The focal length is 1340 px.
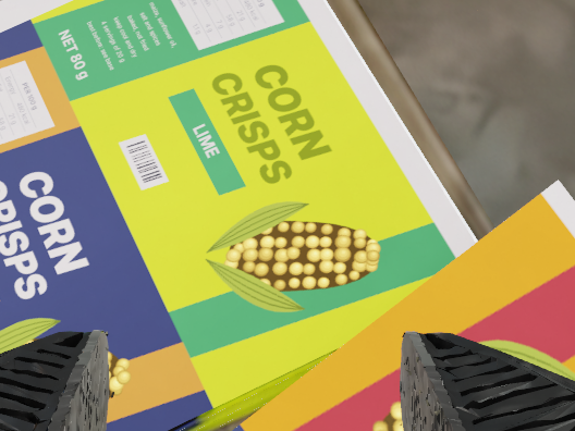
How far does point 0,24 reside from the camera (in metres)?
0.833

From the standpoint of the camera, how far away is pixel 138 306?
2.398 feet

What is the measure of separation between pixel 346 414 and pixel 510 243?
3.73 inches

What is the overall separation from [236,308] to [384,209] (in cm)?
9.9

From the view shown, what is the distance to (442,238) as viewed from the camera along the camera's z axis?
730mm

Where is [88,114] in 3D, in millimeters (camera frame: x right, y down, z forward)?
(-119, -60, 794)

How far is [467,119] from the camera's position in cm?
163.9

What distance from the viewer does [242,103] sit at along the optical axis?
785 mm

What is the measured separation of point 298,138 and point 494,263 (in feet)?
0.865

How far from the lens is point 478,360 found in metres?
0.146

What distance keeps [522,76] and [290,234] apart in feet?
3.212

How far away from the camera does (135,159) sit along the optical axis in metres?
0.775

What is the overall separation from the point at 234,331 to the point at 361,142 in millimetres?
134

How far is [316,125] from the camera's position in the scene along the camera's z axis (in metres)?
0.773

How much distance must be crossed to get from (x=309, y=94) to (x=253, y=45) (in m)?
0.051

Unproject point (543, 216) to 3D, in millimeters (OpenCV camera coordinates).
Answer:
(102, 0, 533)

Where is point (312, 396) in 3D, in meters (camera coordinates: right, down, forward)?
(0.009, 0.068, 0.500)

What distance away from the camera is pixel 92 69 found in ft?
2.654
